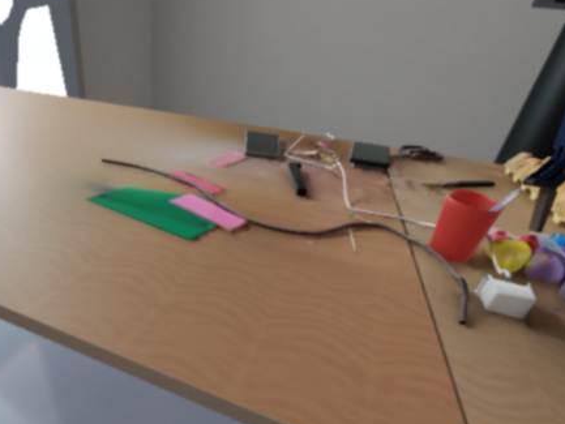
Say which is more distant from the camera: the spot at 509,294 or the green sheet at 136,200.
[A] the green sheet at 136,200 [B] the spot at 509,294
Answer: A
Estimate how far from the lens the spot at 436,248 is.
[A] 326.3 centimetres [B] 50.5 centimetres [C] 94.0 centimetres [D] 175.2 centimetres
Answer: B
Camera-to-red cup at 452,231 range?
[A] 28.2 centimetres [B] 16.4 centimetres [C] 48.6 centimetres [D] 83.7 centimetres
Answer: C
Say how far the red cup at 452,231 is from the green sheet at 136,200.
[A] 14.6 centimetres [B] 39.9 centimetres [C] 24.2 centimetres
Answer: B
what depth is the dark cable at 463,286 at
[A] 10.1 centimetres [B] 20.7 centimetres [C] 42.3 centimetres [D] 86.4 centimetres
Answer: C
